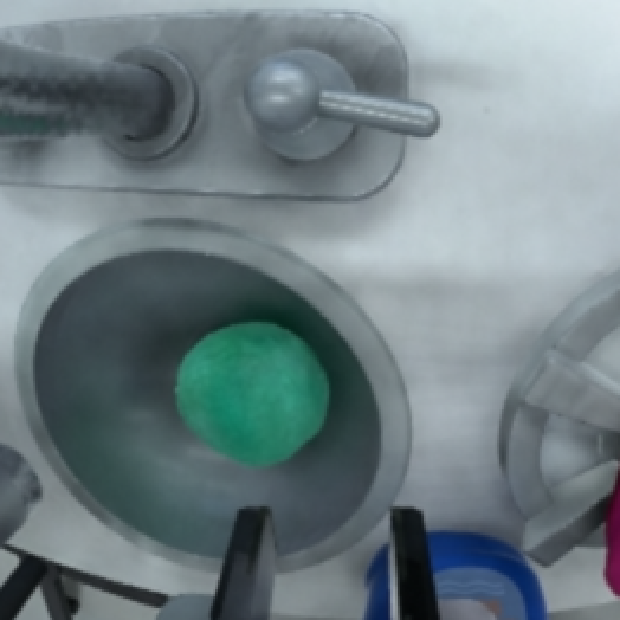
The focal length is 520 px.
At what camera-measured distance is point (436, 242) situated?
0.16 m

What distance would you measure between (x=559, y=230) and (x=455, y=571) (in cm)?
13.1

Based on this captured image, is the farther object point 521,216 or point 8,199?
point 8,199

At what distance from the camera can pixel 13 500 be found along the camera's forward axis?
0.09m

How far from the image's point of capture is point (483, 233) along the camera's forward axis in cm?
16.0

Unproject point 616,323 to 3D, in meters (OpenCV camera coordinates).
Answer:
(0.102, 0.009, 0.153)

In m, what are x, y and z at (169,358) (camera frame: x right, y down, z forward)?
(-0.071, 0.026, 0.256)

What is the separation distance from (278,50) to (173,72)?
3.1 cm

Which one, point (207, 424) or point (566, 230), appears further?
point (207, 424)

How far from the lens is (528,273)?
16.3cm

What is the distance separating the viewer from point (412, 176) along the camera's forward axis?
6.17 inches

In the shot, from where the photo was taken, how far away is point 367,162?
0.456 ft

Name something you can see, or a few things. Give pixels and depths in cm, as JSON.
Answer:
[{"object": "green ball", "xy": [266, 417], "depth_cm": 19.8}, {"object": "toy tap knob", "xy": [285, 110], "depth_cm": 9.0}]

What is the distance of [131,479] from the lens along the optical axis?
240 millimetres

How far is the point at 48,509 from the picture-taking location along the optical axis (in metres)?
0.23

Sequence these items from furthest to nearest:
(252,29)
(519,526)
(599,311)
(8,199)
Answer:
(519,526) > (8,199) > (599,311) > (252,29)

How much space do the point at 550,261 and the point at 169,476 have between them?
203 mm

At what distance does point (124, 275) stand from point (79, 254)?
0.117ft
